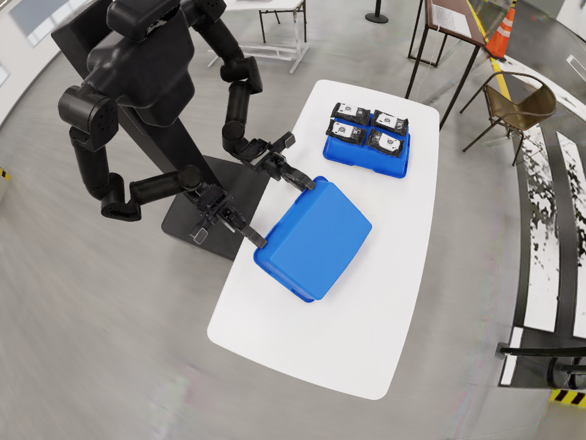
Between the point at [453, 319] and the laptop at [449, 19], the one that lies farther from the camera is the point at [453, 319].
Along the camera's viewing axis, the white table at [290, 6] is 153.0 centimetres out.
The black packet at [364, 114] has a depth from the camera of 86.0 centimetres.
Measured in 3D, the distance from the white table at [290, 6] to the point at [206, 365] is 262.2 centimetres.
